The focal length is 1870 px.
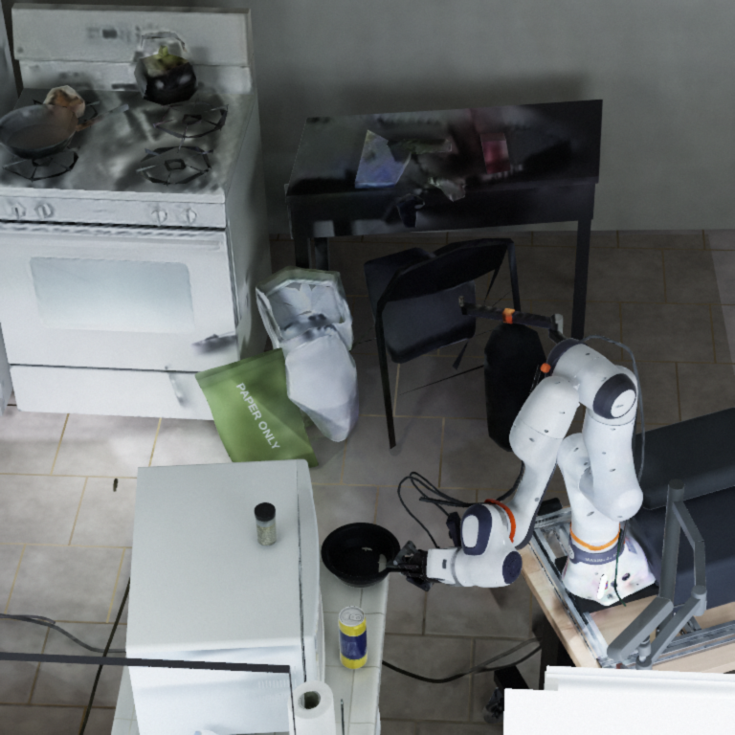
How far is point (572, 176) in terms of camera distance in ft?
18.952

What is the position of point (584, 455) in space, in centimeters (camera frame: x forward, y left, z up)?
(422.8, -49.0, -19.8)

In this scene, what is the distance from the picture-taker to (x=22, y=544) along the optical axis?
18.657ft

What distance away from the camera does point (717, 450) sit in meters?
4.544

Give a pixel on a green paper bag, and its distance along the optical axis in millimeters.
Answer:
(246, 383), 5600 millimeters

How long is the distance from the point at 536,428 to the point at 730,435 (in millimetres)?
836

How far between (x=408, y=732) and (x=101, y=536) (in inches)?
47.03

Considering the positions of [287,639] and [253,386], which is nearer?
[287,639]

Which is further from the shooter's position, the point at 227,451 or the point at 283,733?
the point at 227,451

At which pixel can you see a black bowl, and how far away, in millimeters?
(339,545), 4331 millimeters

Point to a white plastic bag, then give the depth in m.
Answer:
(330, 403), 5.734 m

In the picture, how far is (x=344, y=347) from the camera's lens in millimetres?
5643

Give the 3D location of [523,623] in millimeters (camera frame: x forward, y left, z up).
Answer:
(5389, -450, -737)

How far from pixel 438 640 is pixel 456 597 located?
0.171 m

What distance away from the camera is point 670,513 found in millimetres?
4056

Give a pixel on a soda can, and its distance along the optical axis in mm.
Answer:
(351, 620), 4002 mm

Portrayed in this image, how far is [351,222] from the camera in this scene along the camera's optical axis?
229.77 inches

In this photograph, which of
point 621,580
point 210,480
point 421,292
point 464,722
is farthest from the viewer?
point 421,292

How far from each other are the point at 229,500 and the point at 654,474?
108.3 centimetres

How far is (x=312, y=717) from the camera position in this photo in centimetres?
363.0

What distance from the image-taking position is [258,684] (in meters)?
3.831
